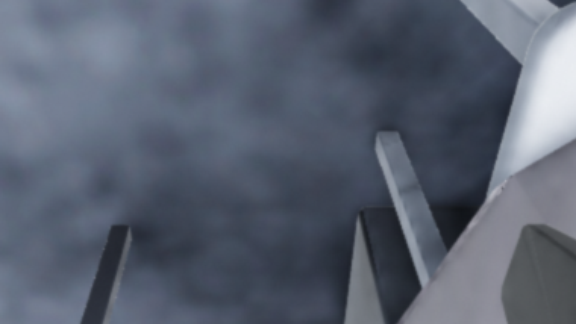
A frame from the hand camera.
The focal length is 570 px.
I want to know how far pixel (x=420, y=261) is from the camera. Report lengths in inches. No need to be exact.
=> Roughly 24 in.
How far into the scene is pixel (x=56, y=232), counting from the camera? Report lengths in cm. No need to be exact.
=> Roughly 91 cm.
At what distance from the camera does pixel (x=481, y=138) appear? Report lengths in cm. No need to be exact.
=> Roughly 86 cm.
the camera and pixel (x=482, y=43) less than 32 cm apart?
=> No.
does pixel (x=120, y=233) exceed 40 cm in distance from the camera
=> Yes.
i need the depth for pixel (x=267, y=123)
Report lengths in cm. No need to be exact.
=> Roughly 82 cm.
